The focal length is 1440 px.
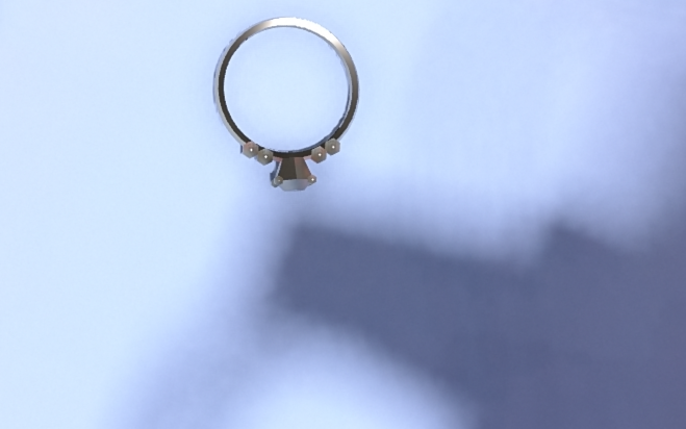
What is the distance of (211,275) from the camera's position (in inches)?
7.63

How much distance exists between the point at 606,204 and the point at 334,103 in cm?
4.1

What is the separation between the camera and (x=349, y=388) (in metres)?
0.196

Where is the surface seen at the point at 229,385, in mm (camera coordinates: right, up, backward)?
(-15, -23, -193)

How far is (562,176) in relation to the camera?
20.3 centimetres

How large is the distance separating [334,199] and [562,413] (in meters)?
0.044

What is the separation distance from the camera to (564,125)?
204mm

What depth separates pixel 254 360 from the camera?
0.636 ft

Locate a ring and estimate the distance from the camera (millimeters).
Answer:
[294,166], 192 millimeters

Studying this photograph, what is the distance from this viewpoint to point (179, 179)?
194 mm

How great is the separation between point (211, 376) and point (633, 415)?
0.060 meters

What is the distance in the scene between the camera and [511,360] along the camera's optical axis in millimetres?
200

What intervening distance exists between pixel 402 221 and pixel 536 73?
0.028 metres

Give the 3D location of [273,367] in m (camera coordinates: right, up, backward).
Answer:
(-0.009, -0.021, -0.194)

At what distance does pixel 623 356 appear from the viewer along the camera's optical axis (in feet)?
0.665
